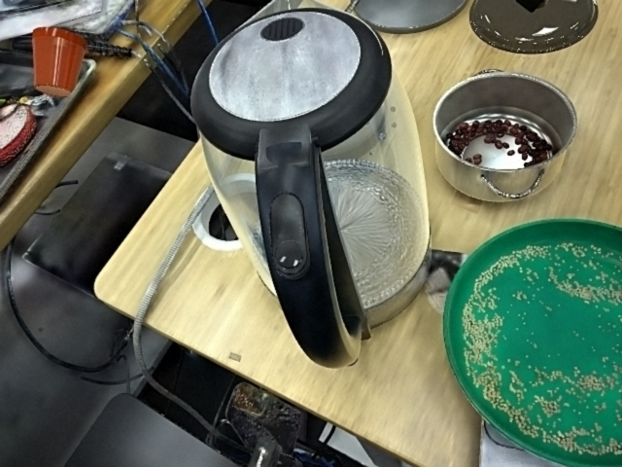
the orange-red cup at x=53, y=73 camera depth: 79.5 centimetres.
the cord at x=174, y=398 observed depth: 58.8 centimetres.
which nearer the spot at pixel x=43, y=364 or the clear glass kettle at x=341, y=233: The clear glass kettle at x=341, y=233.
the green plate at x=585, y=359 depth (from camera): 39.3 centimetres.
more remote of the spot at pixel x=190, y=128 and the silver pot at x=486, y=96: The spot at pixel x=190, y=128.
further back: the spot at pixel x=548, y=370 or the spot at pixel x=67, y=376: The spot at pixel x=67, y=376.
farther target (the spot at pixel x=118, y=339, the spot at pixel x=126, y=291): The spot at pixel x=118, y=339.
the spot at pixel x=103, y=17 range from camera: 90.6 centimetres.
